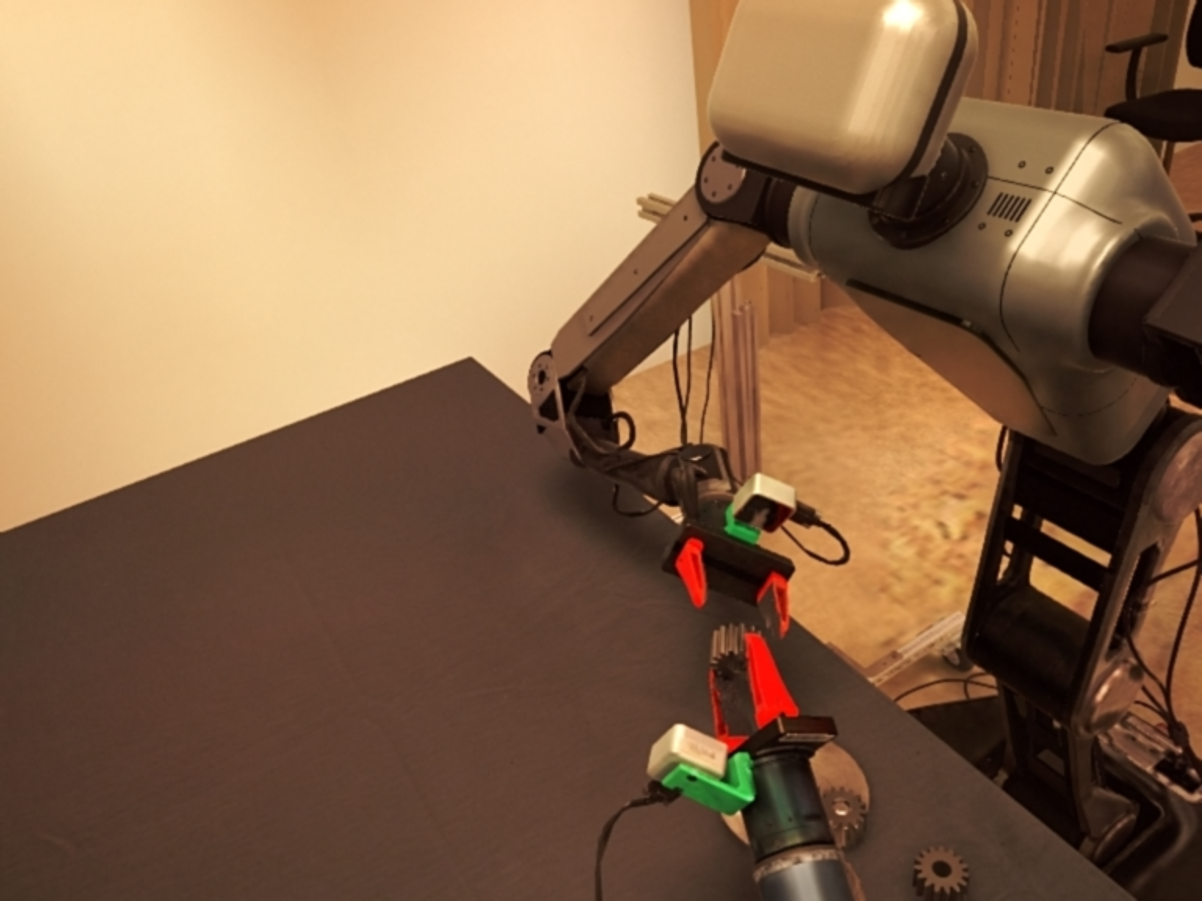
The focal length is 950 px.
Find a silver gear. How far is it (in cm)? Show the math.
Location: (936, 886)
Edges: (914, 873), (968, 873)
Size in pixels = 968 - 914 = 54 px
True size ≈ 4.2 cm
Depth = focal length × true size / size in pixels = 950 × 4.2 / 54 = 73.9 cm
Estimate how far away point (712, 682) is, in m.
0.743
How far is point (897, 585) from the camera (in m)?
2.362
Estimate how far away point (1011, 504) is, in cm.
110.5
